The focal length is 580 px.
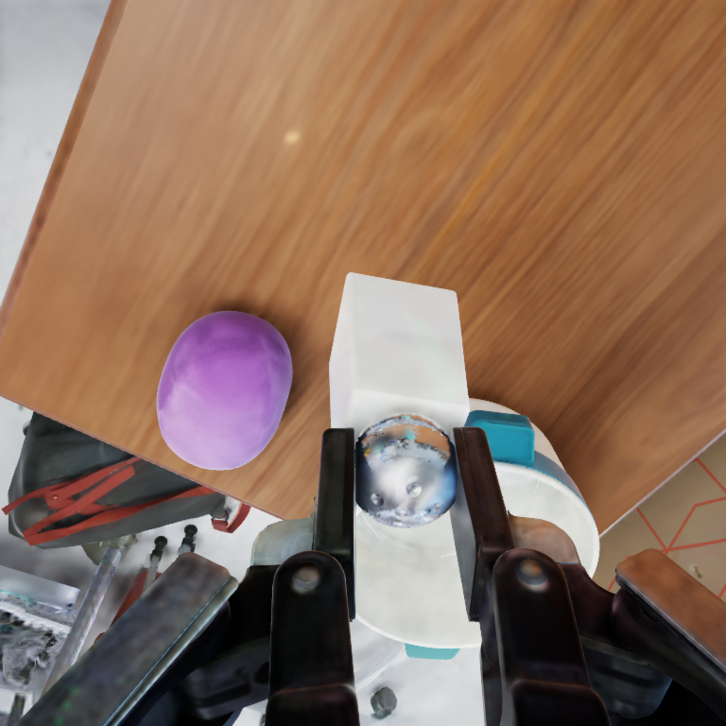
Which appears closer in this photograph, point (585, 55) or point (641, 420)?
point (585, 55)

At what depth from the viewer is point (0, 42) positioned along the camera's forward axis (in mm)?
864

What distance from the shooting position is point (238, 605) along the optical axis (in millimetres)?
98

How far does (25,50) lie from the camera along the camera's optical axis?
870mm

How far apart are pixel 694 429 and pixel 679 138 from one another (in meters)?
0.153

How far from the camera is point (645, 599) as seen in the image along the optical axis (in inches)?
3.49

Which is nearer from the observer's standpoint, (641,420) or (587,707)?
(587,707)

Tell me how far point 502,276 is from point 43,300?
0.210 metres

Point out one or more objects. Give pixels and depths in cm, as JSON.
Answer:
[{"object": "purple rounded toy", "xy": [220, 381], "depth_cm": 22.9}, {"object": "white shaker", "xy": [410, 372], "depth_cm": 14.2}]

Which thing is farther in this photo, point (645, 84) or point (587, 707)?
point (645, 84)

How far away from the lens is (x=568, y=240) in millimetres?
256

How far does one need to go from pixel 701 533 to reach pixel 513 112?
10.13 inches

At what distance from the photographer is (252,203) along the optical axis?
24.6 centimetres

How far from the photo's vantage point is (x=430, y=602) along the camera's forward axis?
12.66 inches

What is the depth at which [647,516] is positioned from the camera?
14.33 inches

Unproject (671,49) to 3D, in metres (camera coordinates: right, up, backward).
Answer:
(0.115, 0.117, -0.218)

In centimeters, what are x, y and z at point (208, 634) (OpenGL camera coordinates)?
(-2.3, -4.1, -8.7)

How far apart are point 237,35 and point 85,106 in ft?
0.217
